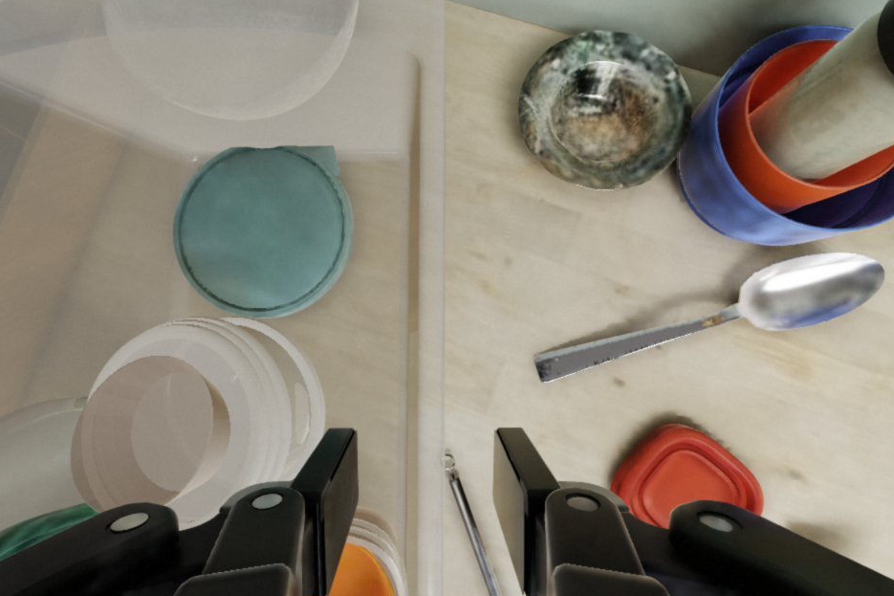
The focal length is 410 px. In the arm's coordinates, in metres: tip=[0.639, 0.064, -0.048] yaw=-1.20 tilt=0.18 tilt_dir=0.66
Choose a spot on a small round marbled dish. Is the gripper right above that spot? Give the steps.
Small round marbled dish: pixel (572, 96)
Going straight down, the gripper lands at: (427, 452)
Error right in the picture ≈ 0.085 m
Error up in the picture ≈ 0.188 m
Picture right, in the arm's axes = (cos(yaw), sin(yaw)) = (cos(-1.20), sin(-1.20)) = (0.362, -0.932)
Picture up, in the arm's axes = (-sin(yaw), cos(yaw)) = (0.932, 0.362)
Move = error right × picture right + error up × picture up = 0.085 × (0.362, -0.932) + 0.188 × (0.932, 0.362) = (0.206, -0.011) m
New position = tip + move = (0.639, 0.064) + (0.206, -0.011) = (0.845, 0.053) m
Distance to move = √(0.206² + (-0.011)²) = 0.206 m
Lined up (within 0.02 m)? 0.206 ≥ 0.02, so no
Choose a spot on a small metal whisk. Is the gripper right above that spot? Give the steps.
Small metal whisk: pixel (491, 578)
Going straight down, the gripper lands at: (427, 452)
Error right in the picture ≈ 0.030 m
Error up in the picture ≈ -0.090 m
Picture right, in the arm's axes = (cos(yaw), sin(yaw)) = (cos(-1.20), sin(-1.20)) = (0.362, -0.932)
Picture up, in the arm's axes = (-sin(yaw), cos(yaw)) = (0.932, 0.362)
Move = error right × picture right + error up × picture up = 0.030 × (0.362, -0.932) + (-0.090) × (0.932, 0.362) = (-0.073, -0.061) m
New position = tip + move = (0.639, 0.064) + (-0.073, -0.061) = (0.566, 0.003) m
Distance to move = √((-0.073)² + (-0.061)²) = 0.095 m
Lined up (within 0.02 m)? 0.095 ≥ 0.02, so no
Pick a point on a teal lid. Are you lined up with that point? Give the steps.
Teal lid: pixel (284, 256)
Going straight down, the gripper lands at: (427, 452)
Error right in the picture ≈ -0.090 m
Error up in the picture ≈ 0.089 m
Picture right, in the arm's axes = (cos(yaw), sin(yaw)) = (cos(-1.20), sin(-1.20)) = (0.362, -0.932)
Picture up, in the arm's axes = (-sin(yaw), cos(yaw)) = (0.932, 0.362)
Move = error right × picture right + error up × picture up = -0.090 × (0.362, -0.932) + 0.089 × (0.932, 0.362) = (0.050, 0.116) m
New position = tip + move = (0.639, 0.064) + (0.050, 0.116) = (0.689, 0.180) m
Distance to move = √(0.050² + 0.116²) = 0.126 m
Lined up (within 0.02 m)? 0.126 ≥ 0.02, so no
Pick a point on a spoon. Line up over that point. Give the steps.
Spoon: pixel (792, 301)
Going straight down, the gripper lands at: (427, 452)
Error right in the picture ≈ 0.202 m
Error up in the picture ≈ 0.060 m
Picture right, in the arm's axes = (cos(yaw), sin(yaw)) = (cos(-1.20), sin(-1.20)) = (0.362, -0.932)
Picture up, in the arm's axes = (-sin(yaw), cos(yaw)) = (0.932, 0.362)
Move = error right × picture right + error up × picture up = 0.202 × (0.362, -0.932) + 0.060 × (0.932, 0.362) = (0.129, -0.167) m
New position = tip + move = (0.639, 0.064) + (0.129, -0.167) = (0.768, -0.103) m
Distance to move = √(0.129² + (-0.167)²) = 0.211 m
Lined up already (within 0.02 m)? 0.211 ≥ 0.02, so no
